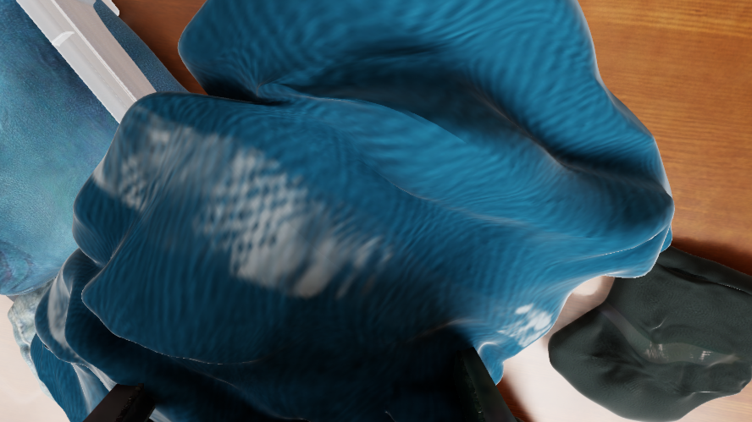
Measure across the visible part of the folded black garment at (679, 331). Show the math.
True size ~ 15.3 cm
Edges: (599, 405), (744, 273)
Size in pixels = sqrt((744 - 599)**2 + (405 - 273)**2) = 196 px
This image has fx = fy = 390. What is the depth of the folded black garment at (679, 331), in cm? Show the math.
Distance from the camera = focal length * true size / size in pixels = 390 * 15.3 / 196 = 30.4 cm
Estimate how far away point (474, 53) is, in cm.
7.4
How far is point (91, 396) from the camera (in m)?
0.14
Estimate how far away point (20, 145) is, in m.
0.29
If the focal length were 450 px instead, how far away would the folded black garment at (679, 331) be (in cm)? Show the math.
Distance from the camera = focal length * true size / size in pixels = 450 * 15.3 / 196 = 35.1 cm
